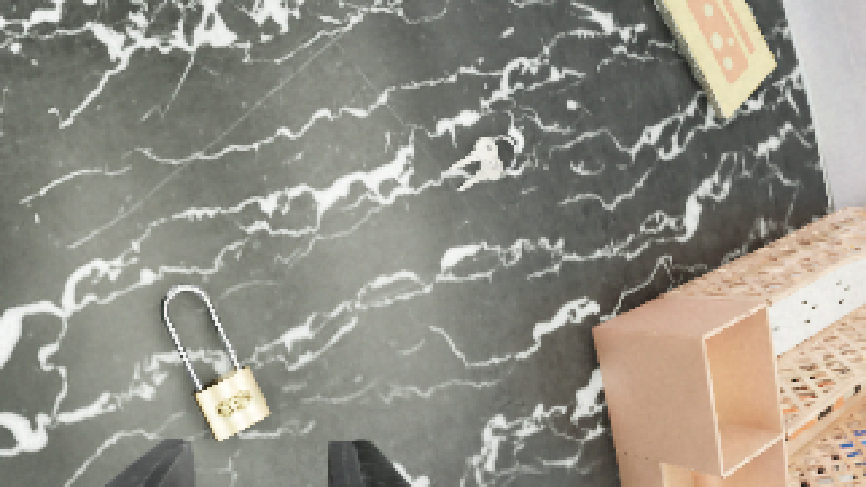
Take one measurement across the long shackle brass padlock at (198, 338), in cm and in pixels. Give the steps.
Actual size ~ 7.5 cm
Opposite edges: (173, 287), (244, 430)
Size in pixels = sqrt((244 - 173)**2 + (430 - 287)**2) = 160 px
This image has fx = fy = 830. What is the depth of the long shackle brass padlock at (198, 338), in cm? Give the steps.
Depth = focal length * actual size / size in pixels = 830 * 7.5 / 160 = 38.9 cm
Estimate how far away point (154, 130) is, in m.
0.38
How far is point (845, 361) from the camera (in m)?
0.49
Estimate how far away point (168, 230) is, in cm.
38.0
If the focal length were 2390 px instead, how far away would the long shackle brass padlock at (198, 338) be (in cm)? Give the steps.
Depth = focal length * actual size / size in pixels = 2390 * 7.5 / 160 = 112.0 cm
